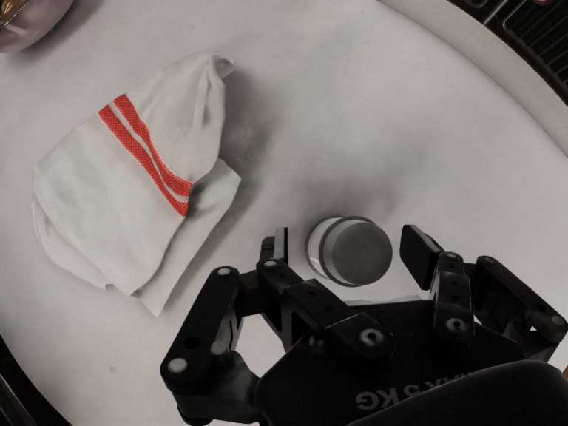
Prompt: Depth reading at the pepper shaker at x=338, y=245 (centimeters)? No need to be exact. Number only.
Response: 13

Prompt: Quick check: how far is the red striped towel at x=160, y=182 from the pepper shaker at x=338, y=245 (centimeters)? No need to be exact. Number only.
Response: 11

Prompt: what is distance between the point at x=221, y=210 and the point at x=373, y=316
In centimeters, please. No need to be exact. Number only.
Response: 11

